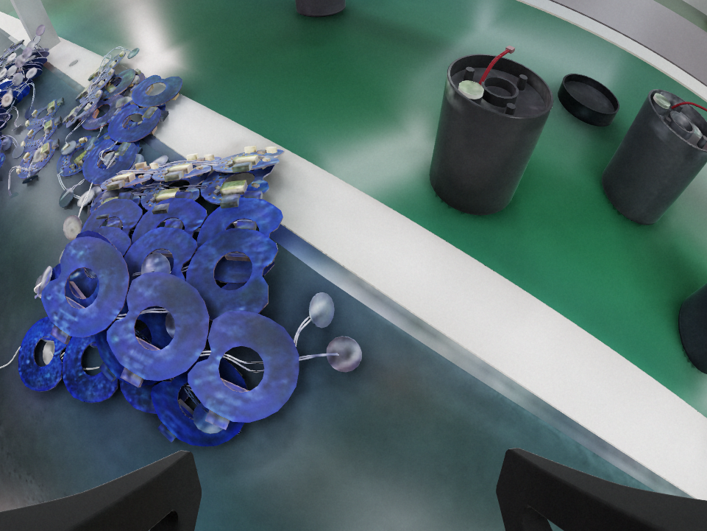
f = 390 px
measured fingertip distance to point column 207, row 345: 5 inches.
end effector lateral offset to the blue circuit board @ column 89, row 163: Left by 8 inches.
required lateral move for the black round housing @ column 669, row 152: Right.
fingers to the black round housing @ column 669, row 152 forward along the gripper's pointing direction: 4 inches.
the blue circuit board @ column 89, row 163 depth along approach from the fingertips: 8 inches.
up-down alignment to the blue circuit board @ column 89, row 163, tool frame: Up by 4 inches.
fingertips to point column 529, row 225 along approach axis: 6 inches.
